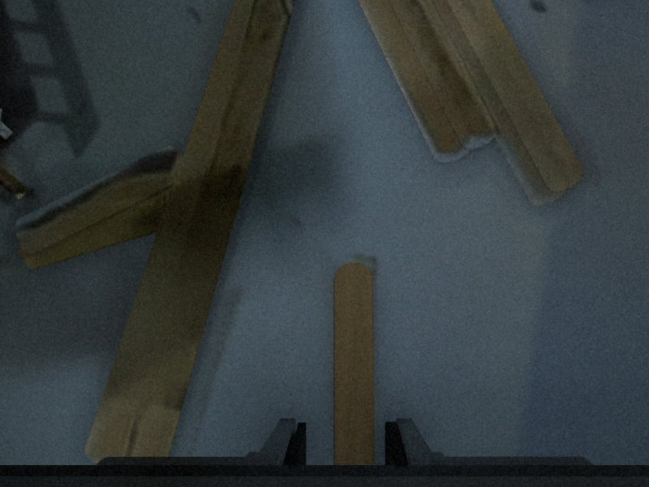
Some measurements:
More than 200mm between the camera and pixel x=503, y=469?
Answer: no
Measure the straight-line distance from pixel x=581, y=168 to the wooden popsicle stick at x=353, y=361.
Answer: approximately 82mm
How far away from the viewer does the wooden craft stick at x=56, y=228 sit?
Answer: approximately 207mm
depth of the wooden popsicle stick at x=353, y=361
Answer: approximately 201mm
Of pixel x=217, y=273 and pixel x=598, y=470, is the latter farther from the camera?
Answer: no
